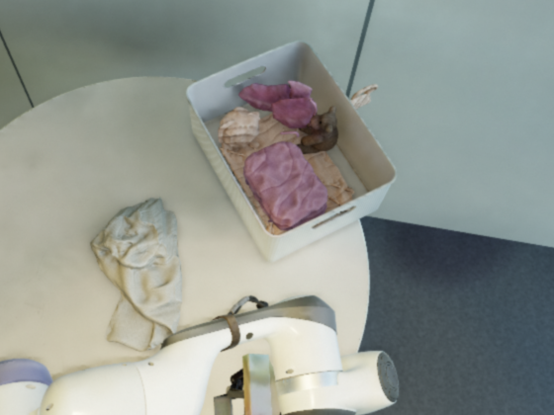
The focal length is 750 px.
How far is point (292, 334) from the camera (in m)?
1.03
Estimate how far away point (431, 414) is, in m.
2.46
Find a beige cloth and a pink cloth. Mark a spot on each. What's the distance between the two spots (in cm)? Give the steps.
Beige cloth: at (148, 251), depth ≈ 149.0 cm
Pink cloth: at (302, 199), depth ≈ 150.8 cm
Gap in the image plane ≈ 32.2 cm
Depth gap = 150.8 − 149.0 = 1.8 cm
Straight-line distance = √(gap in the image plane² + depth gap²) = √(32.2² + 1.8²) = 32.3 cm
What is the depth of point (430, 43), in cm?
183.0
